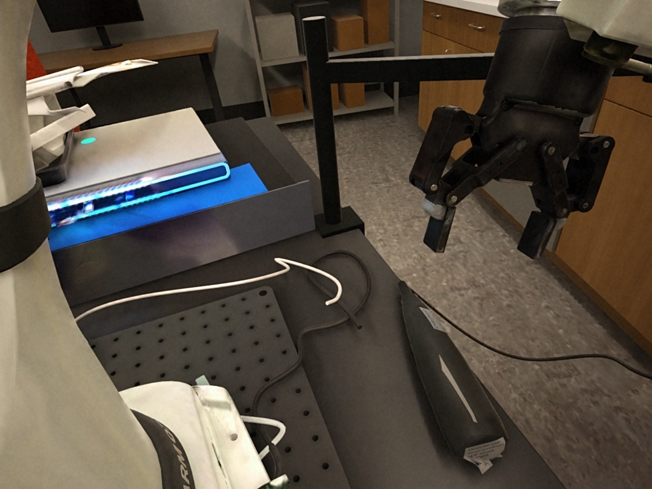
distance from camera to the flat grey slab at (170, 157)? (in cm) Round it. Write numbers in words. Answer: Fifty-nine centimetres.
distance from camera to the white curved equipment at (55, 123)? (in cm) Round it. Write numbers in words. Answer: Fifty-five centimetres.
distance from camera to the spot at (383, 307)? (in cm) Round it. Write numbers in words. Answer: Forty-eight centimetres.
